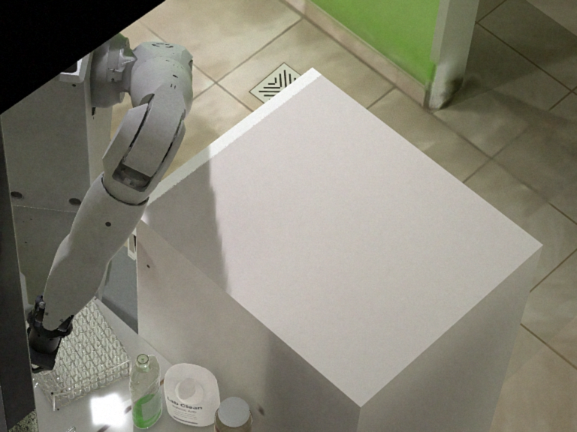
Seen from the camera, the surface at column 433, row 285 lies at a depth of 11 ft.
The surface at column 330, row 151 lies at a distance from the clear rack at column 92, row 350 of about 2 ft.
Straight-line distance, the surface at column 433, row 285 to the surface at column 153, row 51: 2 ft.
From where the picture was taken, the clear rack at column 92, row 350 is about 12 ft away.
The distance from the camera to the clear bottle at column 145, row 389 is 12 ft.
In camera coordinates, the surface at column 431, row 326 has a depth of 11 ft.
From the viewpoint of this photo, the surface at column 330, row 151 is 12 ft away.
The distance from the camera to the surface at column 384, row 211 comes out to 12 ft.
